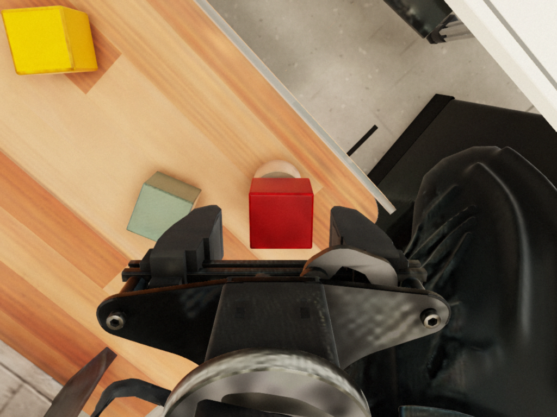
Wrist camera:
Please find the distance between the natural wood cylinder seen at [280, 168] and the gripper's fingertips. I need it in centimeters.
roughly 5.6 centimeters
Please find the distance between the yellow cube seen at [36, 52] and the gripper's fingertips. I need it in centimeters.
roughly 14.3 centimeters
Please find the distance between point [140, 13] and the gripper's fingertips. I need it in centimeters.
roughly 14.1 centimeters
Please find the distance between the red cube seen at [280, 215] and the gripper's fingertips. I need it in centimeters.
roughly 1.7 centimeters
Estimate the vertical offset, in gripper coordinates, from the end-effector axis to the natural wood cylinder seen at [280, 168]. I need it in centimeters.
up 1.5 centimeters
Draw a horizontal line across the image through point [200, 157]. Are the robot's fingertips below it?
yes
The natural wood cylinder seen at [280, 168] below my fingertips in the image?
no
